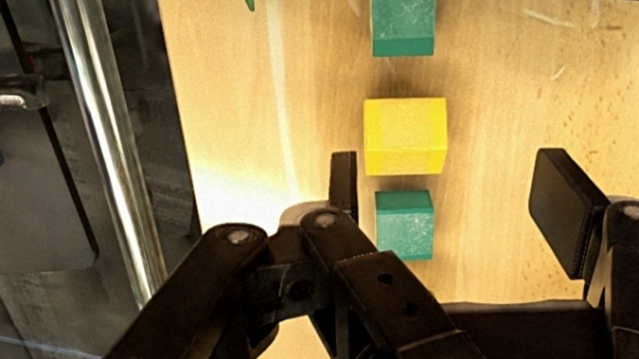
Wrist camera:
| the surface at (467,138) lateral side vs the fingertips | right |
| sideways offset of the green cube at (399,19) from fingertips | left 0.5 centimetres |
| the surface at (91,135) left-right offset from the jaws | left 17.8 centimetres |
